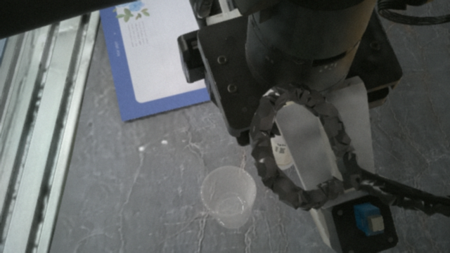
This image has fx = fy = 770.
- How wide is the small clear cup from the gripper's point of view (millimeters)?
= 45
- please estimate depth for the small clear cup
I need it in millimeters.
= 663
